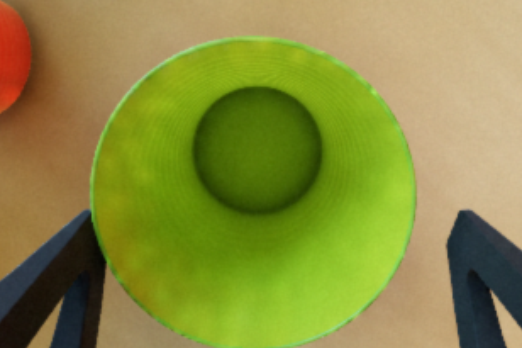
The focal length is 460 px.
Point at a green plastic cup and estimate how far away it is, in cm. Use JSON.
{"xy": [314, 218], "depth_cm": 16.2}
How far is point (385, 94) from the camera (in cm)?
18.0
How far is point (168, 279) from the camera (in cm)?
12.3
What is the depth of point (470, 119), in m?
0.182
